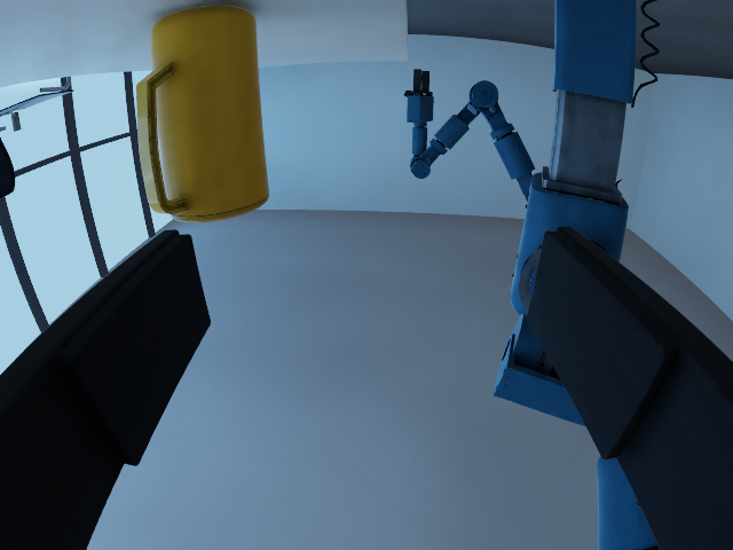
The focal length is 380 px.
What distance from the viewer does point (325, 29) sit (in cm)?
57.4

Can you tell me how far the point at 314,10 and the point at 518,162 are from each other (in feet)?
2.465

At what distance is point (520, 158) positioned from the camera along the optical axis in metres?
0.976

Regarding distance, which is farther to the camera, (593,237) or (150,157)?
(593,237)

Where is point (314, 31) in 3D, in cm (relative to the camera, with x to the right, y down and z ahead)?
(-9.6, -45.0, 59.2)

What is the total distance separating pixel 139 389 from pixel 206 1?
17.24 inches

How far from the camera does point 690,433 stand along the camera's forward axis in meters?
0.031

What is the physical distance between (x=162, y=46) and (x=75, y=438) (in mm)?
456

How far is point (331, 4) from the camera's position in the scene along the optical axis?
1.284 ft

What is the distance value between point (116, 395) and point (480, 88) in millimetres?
1070

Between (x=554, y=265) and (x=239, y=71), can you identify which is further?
(x=239, y=71)

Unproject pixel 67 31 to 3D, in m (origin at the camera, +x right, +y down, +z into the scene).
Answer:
(-0.339, -0.276, 0.265)

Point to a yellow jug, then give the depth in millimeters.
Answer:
(225, 167), 410 millimeters

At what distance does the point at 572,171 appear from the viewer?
57.4 centimetres

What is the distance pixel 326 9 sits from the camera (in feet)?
1.386

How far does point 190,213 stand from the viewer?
0.423 m

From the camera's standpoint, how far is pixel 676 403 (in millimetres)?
35

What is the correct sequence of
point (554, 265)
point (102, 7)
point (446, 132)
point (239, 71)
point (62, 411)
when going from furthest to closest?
point (446, 132) > point (239, 71) > point (102, 7) > point (554, 265) > point (62, 411)
